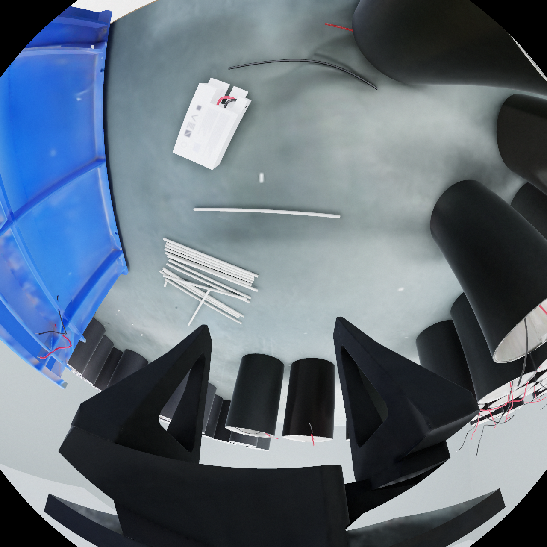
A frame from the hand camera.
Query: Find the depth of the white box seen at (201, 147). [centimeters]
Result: 17.9 cm
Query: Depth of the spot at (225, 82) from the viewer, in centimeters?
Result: 15.3 cm
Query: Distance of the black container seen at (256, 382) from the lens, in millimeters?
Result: 400 mm
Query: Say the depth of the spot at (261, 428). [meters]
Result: 0.339 m
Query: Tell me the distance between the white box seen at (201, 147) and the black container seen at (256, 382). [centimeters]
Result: 38.7 cm
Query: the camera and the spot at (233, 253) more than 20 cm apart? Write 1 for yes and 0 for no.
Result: 1
